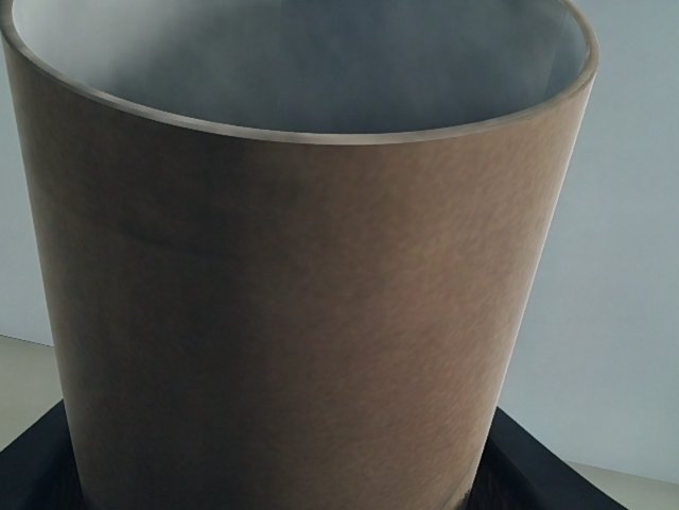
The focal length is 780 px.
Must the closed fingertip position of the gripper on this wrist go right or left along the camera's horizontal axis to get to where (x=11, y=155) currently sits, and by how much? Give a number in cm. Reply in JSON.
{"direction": "left", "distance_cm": 25.0}

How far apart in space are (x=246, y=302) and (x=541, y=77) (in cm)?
4.0

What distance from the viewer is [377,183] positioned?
5.1cm

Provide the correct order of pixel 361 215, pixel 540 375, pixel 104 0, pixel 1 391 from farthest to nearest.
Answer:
pixel 1 391, pixel 540 375, pixel 104 0, pixel 361 215

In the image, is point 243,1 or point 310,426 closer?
point 310,426

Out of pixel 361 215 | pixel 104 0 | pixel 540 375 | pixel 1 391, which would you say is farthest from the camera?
pixel 1 391

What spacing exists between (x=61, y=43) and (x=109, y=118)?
0.030 m

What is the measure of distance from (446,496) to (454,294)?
3.1cm

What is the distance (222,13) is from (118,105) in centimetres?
4.5

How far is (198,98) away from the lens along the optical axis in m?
0.096

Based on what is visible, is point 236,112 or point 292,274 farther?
point 236,112

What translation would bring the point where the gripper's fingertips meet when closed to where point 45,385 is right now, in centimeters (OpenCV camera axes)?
(-25.3, 8.7, 56.8)

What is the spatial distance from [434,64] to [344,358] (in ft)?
0.147

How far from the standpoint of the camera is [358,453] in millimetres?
68

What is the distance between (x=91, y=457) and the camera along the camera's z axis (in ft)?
0.256

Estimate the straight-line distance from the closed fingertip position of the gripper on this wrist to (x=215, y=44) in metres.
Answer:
0.063

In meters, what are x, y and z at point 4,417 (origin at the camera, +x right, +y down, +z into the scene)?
(-0.286, 0.138, 0.658)

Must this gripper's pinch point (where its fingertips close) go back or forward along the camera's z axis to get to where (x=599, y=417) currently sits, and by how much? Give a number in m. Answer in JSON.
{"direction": "forward", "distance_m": 0.516}

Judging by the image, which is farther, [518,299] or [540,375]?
[540,375]

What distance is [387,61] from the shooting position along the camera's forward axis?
94mm

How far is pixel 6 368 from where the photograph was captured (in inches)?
27.70

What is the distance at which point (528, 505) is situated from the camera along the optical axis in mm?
87

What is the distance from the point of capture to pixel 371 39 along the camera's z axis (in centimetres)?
9.4

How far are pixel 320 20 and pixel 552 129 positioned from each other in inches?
1.77

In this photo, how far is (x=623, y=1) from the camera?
1.488 ft

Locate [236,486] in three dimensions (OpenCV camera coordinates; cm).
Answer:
(-0.9, 2.0, 6.9)

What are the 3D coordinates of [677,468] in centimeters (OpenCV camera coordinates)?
(28.2, 17.7, 65.5)
